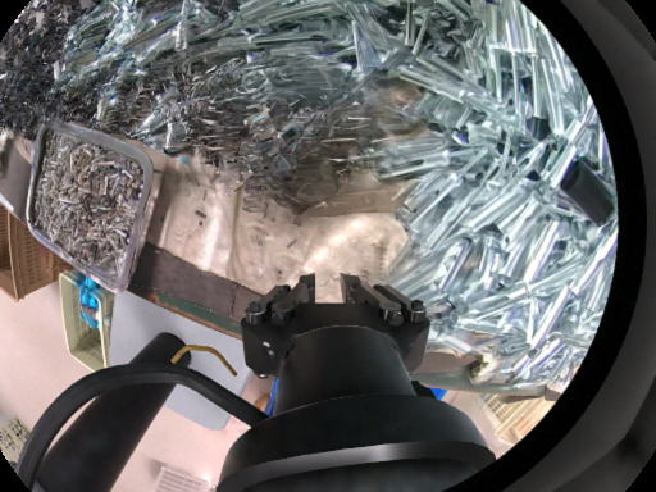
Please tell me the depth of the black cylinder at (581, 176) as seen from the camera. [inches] The black cylinder at (581, 176) lies at roughly 5.5 inches from the camera.
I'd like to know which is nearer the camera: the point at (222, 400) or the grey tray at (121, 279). Out of the point at (222, 400) and the grey tray at (121, 279), closest to the camera is the point at (222, 400).
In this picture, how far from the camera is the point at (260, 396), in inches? From the lens, the point at (260, 396) is about 36.7 inches away.
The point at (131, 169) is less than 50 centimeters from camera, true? yep
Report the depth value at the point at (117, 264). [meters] From the lens, the point at (117, 264) is about 0.258 meters away.
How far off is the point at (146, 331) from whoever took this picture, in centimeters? Along the camera's viewing axis, the point at (146, 331) is 61.7 centimeters out.
